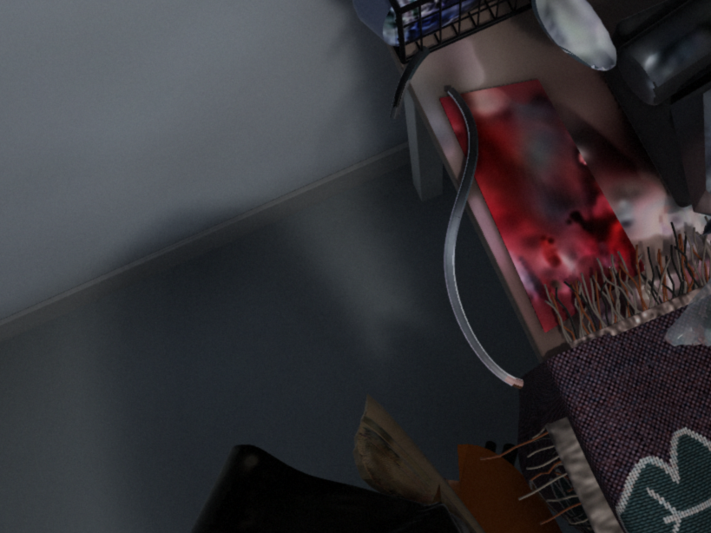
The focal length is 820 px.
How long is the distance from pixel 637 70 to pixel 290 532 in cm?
39.9

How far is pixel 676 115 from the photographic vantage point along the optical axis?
58.4 centimetres

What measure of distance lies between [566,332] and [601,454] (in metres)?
0.09

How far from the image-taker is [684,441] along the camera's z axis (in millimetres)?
612

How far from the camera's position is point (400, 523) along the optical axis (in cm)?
55.1

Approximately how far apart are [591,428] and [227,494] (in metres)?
0.27

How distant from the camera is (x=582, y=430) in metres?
0.62

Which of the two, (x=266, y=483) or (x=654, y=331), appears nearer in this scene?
(x=266, y=483)

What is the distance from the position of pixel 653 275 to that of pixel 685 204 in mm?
62

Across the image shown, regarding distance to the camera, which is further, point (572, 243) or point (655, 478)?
point (572, 243)

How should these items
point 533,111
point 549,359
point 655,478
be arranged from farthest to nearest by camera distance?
1. point 533,111
2. point 549,359
3. point 655,478

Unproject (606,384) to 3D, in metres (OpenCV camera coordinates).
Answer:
(0.187, 0.088, 0.618)

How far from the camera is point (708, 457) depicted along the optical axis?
0.61 metres

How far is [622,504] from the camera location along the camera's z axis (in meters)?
0.60

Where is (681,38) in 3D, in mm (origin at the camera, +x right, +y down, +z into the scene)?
(229, -160, 574)

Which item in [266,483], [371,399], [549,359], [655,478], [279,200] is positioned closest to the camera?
[266,483]

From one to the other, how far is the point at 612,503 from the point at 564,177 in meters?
0.25

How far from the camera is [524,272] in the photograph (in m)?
0.65

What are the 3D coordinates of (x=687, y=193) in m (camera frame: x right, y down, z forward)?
(0.251, -0.055, 0.620)

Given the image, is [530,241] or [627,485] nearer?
[627,485]

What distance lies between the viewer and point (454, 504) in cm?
68.0

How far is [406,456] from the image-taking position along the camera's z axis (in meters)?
0.70

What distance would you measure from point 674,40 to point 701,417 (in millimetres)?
277
